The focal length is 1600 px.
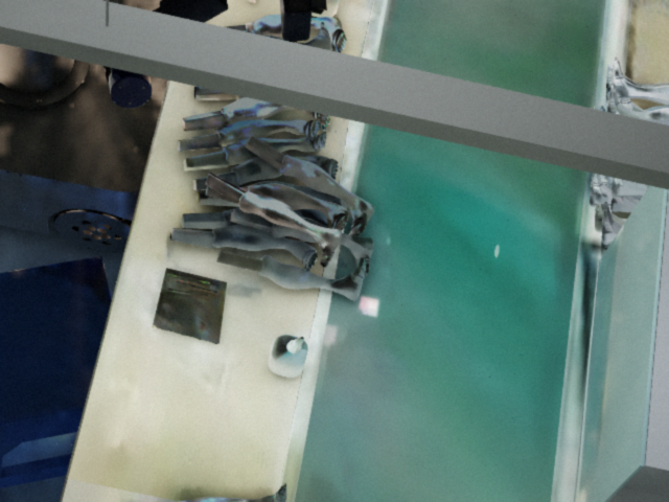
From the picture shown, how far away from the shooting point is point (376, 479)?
2661 mm

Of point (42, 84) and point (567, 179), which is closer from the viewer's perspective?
point (567, 179)

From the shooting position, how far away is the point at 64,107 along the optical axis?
3.36 m

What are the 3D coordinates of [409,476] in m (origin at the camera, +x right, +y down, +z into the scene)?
(0.125, 0.376, 2.671)

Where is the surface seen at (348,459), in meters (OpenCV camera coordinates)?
(0.024, 0.348, 2.669)

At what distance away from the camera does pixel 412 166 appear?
2.93 meters

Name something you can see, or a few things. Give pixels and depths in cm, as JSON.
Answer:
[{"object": "model leg", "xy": [257, 241], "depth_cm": 277.7}]

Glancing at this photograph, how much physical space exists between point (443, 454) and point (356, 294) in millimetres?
314

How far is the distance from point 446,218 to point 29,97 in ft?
3.26

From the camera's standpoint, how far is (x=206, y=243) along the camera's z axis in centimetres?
277.2

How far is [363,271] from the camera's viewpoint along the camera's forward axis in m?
2.77

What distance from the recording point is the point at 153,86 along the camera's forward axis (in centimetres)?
341.5

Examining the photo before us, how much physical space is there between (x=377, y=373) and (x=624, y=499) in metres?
0.50

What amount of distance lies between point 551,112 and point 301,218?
1.11 metres

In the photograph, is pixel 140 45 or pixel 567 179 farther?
pixel 567 179

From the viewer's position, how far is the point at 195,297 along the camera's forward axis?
2.75 meters

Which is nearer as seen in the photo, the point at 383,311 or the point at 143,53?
the point at 143,53

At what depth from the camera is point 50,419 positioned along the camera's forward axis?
297.2cm
